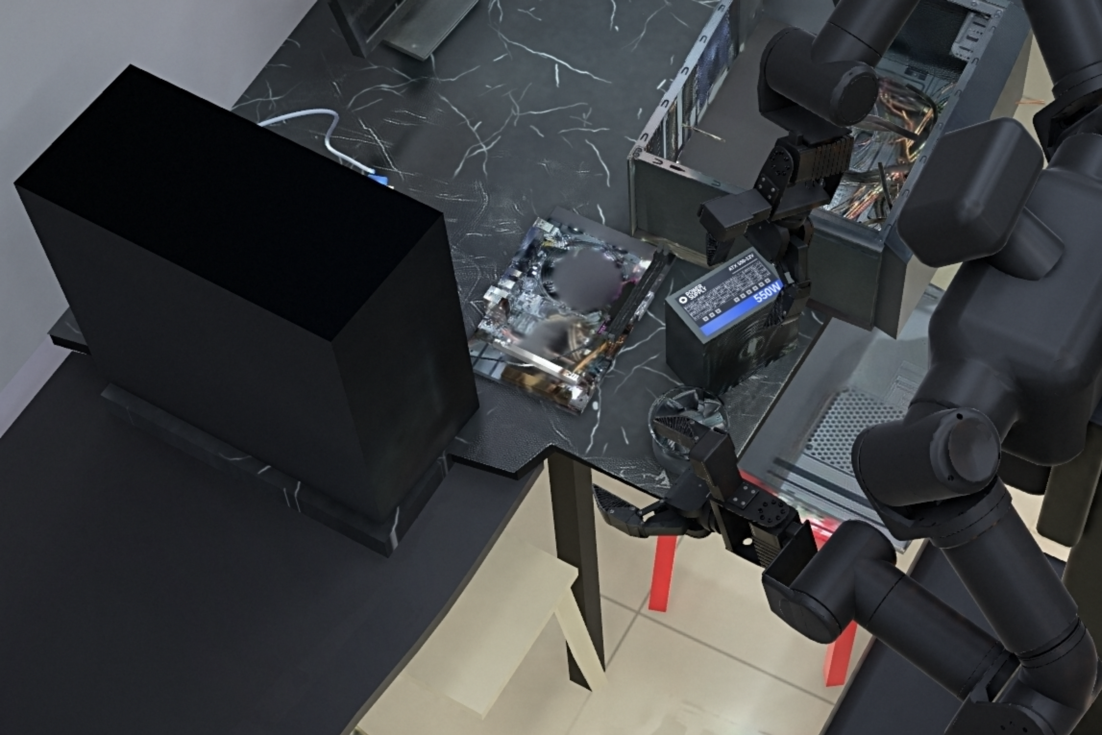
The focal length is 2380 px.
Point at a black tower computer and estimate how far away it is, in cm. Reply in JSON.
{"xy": [327, 384], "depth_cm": 260.1}
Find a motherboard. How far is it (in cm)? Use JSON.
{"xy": [583, 302], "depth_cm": 301.0}
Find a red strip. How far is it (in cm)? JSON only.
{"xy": [659, 596], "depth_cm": 366.5}
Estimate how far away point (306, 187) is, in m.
2.600
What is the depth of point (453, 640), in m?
3.216
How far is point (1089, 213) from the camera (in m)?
2.431
